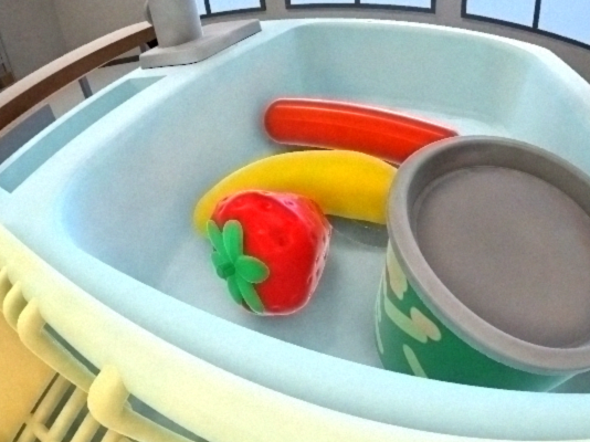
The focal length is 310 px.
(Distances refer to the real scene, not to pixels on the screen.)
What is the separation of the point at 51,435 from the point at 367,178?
0.131 meters

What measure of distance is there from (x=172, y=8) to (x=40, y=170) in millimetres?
113

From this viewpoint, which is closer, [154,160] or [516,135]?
[154,160]

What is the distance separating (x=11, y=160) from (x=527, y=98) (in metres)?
0.267

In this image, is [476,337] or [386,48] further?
[386,48]

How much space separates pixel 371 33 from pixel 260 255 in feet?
0.598

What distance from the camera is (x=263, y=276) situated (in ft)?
0.256

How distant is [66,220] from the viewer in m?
0.069

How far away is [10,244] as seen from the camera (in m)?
0.046

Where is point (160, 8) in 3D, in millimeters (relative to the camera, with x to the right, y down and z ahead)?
(-74, -115, 132)

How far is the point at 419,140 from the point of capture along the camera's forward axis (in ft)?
0.434

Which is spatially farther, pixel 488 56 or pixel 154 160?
pixel 488 56

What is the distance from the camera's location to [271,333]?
0.330 ft

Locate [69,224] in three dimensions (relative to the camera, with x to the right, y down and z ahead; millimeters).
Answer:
(-61, 2, 69)

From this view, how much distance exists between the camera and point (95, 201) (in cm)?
8.6

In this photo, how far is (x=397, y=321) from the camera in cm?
6.5

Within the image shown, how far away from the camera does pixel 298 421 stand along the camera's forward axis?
1.01 inches

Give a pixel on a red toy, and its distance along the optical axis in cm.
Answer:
(252, 239), 8.0 cm
